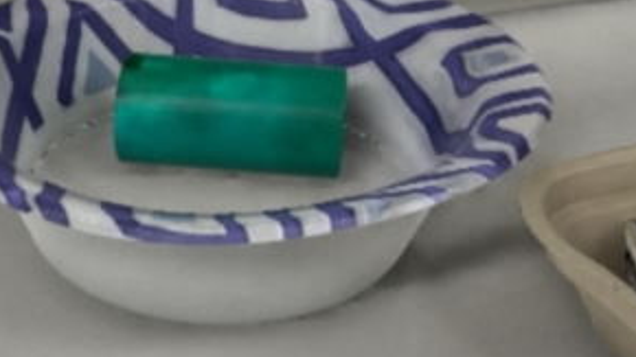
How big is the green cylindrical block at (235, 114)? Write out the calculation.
Physical size ≈ 5.9 cm
Edges: (114, 106), (344, 123)
Apparent size = sqrt((344 - 114)^2 + (123 - 106)^2) = 231 px
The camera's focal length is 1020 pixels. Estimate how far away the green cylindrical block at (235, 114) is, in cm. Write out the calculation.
Depth = focal length * physical size / apparent size = 1020 * 5.9 / 231 = 26.1 cm
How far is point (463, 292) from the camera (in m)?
0.24
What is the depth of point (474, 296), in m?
0.24
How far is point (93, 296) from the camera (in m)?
0.23
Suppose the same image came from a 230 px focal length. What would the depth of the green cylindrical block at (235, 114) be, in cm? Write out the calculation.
Depth = focal length * physical size / apparent size = 230 * 5.9 / 231 = 5.9 cm
